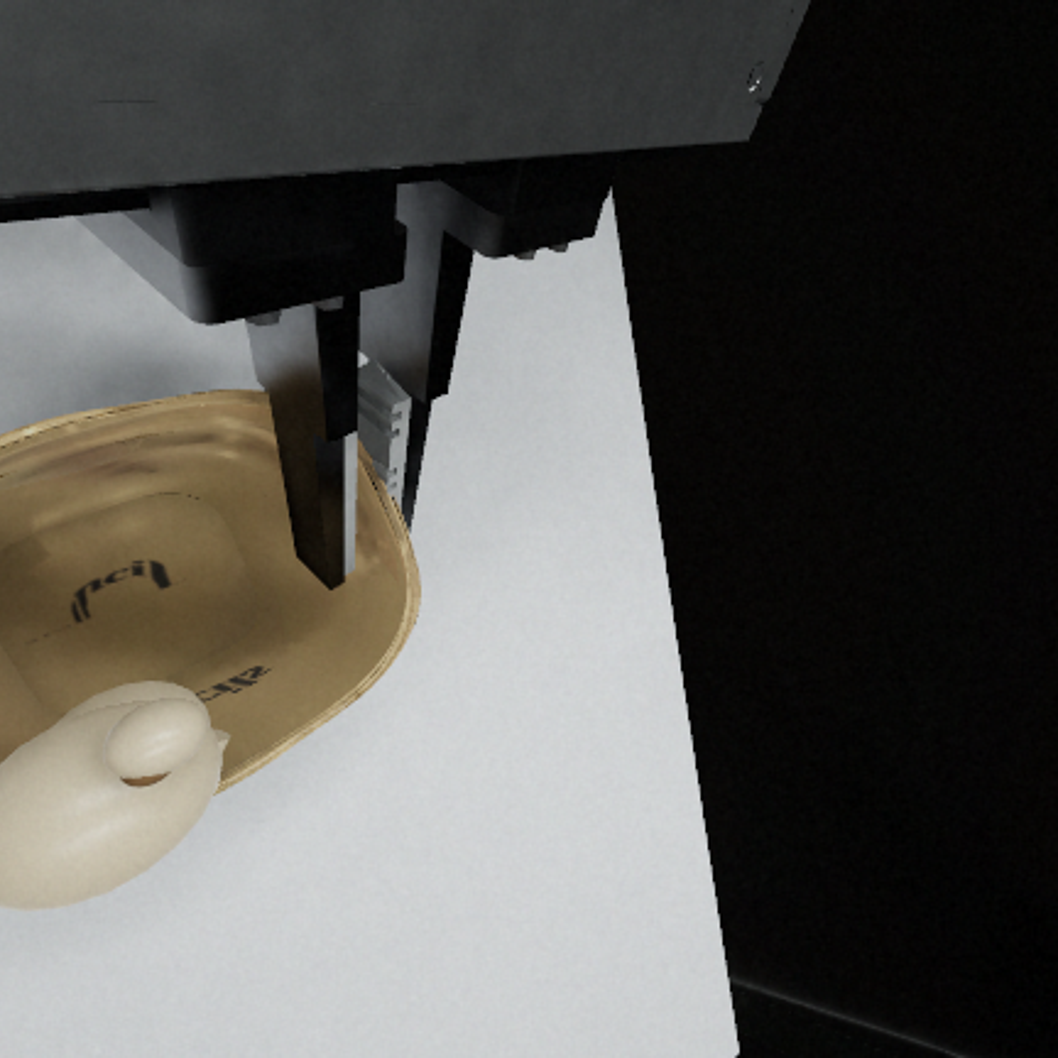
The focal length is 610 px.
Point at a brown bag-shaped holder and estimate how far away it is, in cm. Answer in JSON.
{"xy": [6, 630], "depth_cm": 13.3}
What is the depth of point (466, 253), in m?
0.094
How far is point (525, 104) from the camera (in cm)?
7.0
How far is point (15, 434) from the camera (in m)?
0.086
